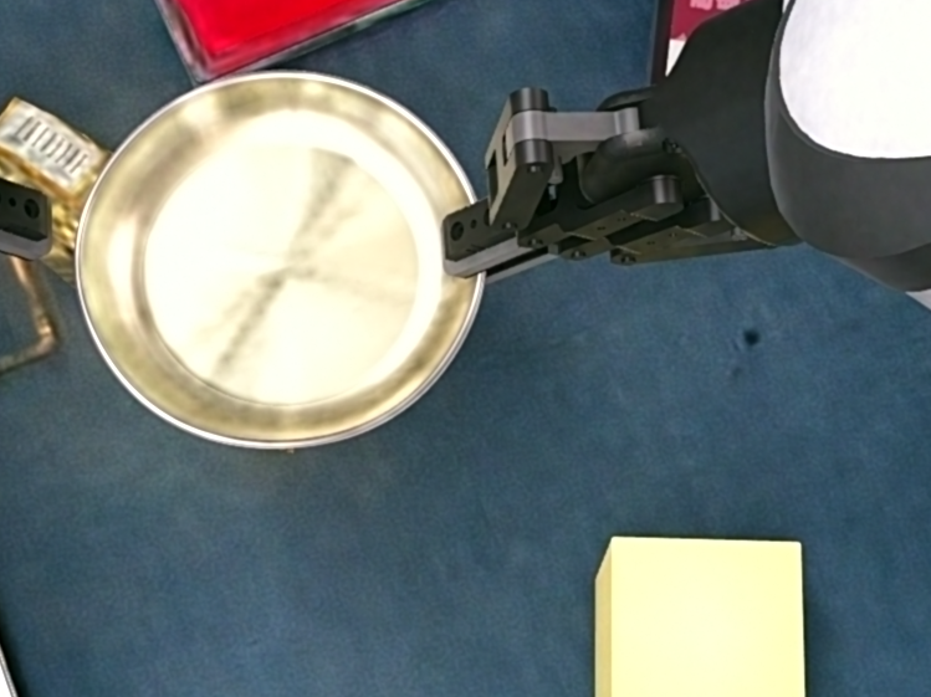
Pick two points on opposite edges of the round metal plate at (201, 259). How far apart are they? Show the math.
Physical span ≈ 13.3 cm
Opposite edges: (255, 72), (300, 447)
Span in the image = sqrt((300 - 255)^2 + (447 - 72)^2) = 378 px
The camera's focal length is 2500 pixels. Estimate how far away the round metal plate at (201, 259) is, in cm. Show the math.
Depth = focal length * physical span / span in the image = 2500 * 13.3 / 378 = 88.0 cm
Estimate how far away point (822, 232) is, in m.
0.57
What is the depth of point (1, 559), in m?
0.97
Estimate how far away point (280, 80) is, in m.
0.86
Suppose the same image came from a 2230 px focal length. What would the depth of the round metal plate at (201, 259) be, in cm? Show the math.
Depth = focal length * physical span / span in the image = 2230 * 13.3 / 378 = 78.5 cm
